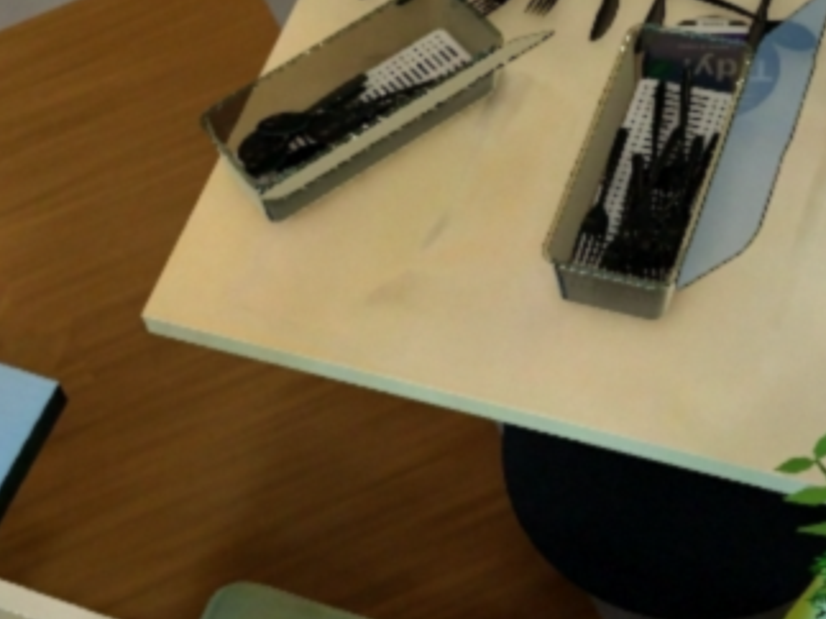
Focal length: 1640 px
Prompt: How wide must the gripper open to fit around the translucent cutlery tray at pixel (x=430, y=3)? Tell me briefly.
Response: roughly 0.12 metres

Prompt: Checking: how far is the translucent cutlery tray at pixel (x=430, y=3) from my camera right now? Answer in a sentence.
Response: It's roughly 1.49 metres from the lens.

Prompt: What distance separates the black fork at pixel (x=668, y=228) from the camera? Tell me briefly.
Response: About 1.35 metres from the camera.

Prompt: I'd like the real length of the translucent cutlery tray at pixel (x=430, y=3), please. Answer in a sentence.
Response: It's about 0.27 metres long.

